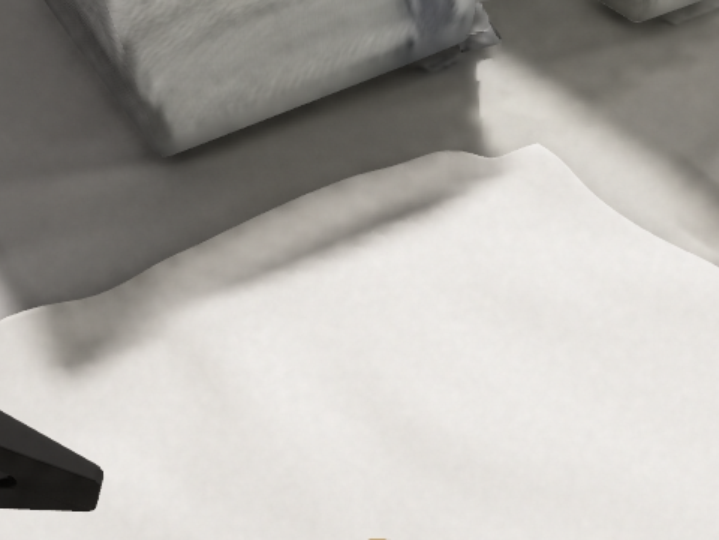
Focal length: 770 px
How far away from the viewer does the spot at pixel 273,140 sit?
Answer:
434 mm.
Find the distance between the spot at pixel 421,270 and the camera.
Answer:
362 mm.
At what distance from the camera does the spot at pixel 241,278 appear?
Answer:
361 mm.
